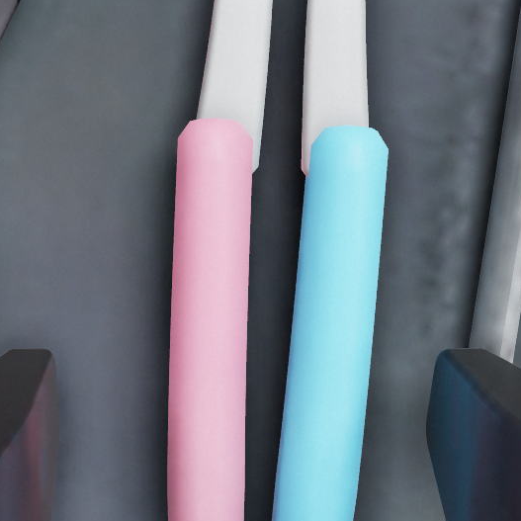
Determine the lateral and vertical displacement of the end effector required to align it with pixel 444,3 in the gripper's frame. The move is 2.1 cm to the right and 3.4 cm up.
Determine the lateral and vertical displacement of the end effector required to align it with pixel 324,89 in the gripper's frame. The move is 0.8 cm to the right and 2.7 cm up.
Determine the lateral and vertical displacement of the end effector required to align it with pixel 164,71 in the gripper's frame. The move is 0.8 cm to the left and 2.7 cm up.
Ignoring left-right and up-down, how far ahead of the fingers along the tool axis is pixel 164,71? 1.9 cm in the pointing direction.
